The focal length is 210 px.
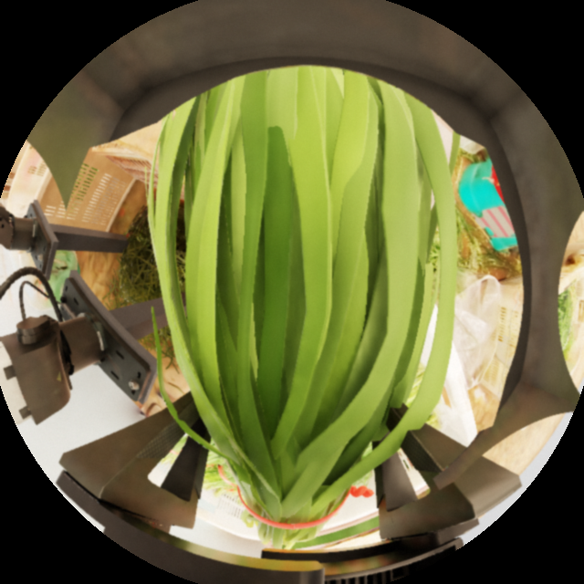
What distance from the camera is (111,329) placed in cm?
19.2

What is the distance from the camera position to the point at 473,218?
0.528 m

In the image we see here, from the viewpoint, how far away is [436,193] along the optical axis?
5.8cm

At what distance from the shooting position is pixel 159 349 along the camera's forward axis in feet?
0.206

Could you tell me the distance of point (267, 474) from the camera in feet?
0.200

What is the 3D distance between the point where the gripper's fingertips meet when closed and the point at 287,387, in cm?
3.7

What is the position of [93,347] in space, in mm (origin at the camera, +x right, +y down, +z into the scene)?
(-234, 65, 165)

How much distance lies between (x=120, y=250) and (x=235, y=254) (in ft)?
2.073

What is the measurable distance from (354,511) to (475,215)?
953 millimetres

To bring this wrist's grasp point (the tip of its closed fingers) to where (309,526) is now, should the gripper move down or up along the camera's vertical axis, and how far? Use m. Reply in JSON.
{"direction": "down", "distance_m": 0.082}

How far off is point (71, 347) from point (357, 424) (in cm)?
26.7

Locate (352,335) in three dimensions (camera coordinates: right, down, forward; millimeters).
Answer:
(18, 13, 61)

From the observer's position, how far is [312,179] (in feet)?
0.158

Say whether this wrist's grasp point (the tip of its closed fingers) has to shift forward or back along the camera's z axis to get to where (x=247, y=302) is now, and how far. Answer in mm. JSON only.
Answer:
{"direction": "back", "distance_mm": 39}

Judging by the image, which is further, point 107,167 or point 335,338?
point 107,167

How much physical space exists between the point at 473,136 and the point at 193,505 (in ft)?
0.424

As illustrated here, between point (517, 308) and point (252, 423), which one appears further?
point (517, 308)

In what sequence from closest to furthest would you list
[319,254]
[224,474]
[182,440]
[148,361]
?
[319,254] < [148,361] < [182,440] < [224,474]

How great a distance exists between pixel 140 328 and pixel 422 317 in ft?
1.184

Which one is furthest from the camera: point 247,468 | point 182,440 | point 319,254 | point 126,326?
point 182,440

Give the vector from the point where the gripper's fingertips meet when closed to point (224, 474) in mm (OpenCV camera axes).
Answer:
(-168, 406, 273)

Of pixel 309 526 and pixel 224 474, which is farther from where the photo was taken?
pixel 224 474

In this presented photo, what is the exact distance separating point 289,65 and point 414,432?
8.7cm

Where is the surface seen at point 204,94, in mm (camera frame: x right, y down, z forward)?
(-42, -95, 63)

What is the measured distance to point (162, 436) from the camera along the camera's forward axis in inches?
1.86

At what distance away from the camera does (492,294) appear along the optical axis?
0.428 metres

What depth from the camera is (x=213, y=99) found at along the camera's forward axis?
0.212ft
